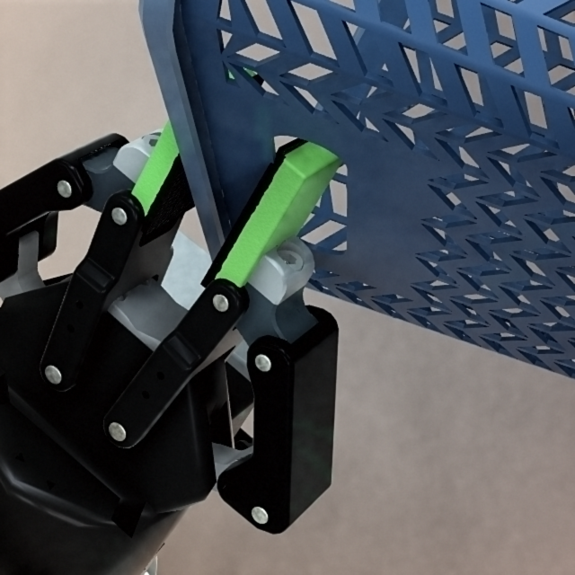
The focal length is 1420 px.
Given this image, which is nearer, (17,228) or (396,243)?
(396,243)

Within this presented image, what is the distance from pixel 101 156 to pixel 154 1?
121mm

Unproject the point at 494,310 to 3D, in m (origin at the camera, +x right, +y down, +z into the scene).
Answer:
(0.057, 0.006, 0.394)

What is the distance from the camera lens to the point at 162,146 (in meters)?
0.364

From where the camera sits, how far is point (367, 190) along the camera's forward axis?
34.0 cm

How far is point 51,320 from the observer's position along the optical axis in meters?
0.408

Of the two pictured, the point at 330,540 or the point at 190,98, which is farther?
the point at 330,540

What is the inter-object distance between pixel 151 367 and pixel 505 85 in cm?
15.1

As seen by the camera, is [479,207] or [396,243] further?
[396,243]

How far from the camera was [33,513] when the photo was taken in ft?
1.328

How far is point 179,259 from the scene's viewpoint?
0.517m

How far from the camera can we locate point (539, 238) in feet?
1.072

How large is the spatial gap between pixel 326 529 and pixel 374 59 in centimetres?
30.1

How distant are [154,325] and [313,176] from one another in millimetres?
75

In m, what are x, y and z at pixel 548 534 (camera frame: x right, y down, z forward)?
(0.130, 0.122, 0.706)

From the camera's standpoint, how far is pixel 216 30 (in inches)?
11.25

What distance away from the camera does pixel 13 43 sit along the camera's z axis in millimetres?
805
